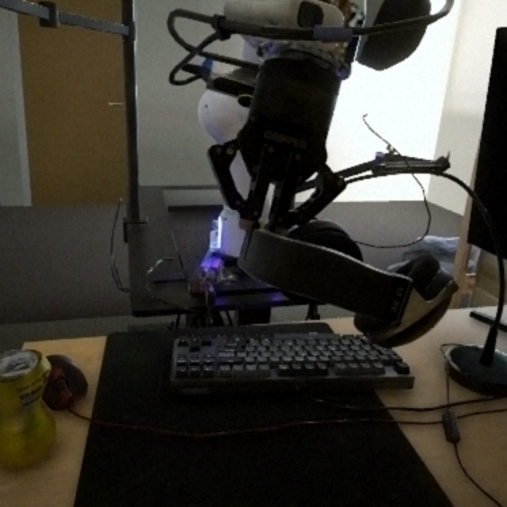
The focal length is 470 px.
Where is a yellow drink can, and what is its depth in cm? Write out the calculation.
Pixel: (11, 435)
Endpoints: (15, 349), (25, 464)
Size in pixels = sqrt((25 - 15)**2 + (464 - 349)**2) = 115 px
Physical size ~ 12.9 cm
Depth = focal length * physical size / size in pixels = 470 * 12.9 / 115 = 52.7 cm
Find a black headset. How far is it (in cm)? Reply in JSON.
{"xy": [395, 308], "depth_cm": 37.1}
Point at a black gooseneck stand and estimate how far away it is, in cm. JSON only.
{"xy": [480, 369], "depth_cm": 74.1}
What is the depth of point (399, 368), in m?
0.705
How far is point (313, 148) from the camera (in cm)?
42.4
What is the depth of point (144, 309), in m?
0.992
